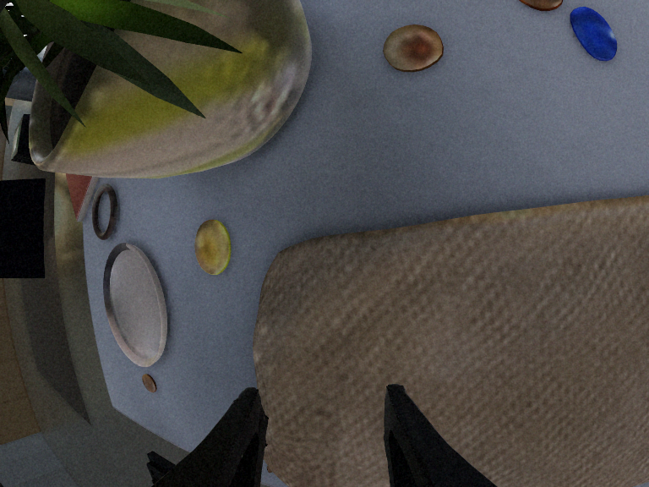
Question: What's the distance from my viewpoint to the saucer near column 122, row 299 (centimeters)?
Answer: approx. 31.8 cm

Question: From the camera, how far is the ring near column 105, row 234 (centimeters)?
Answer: approx. 32.6 cm

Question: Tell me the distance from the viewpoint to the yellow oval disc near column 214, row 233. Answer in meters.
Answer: approx. 0.244 m

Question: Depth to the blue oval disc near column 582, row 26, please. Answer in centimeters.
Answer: approx. 11.6 cm

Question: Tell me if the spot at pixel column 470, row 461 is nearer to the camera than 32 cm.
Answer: yep

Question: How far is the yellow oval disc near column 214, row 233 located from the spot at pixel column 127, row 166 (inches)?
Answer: approx. 4.6 in

